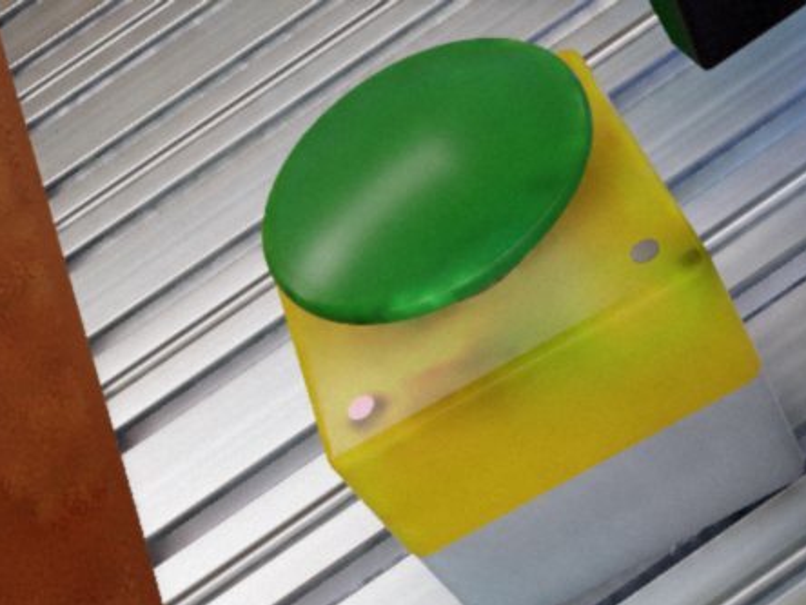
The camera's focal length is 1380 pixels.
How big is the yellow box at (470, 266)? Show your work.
Physical size: about 10.4 cm
Endpoints: (369, 76), (629, 567)
Size in the image = sqrt((629 - 369)^2 + (567 - 76)^2) = 556 px
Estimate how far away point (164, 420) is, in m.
0.359
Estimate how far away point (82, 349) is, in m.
0.376
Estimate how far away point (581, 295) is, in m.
0.225
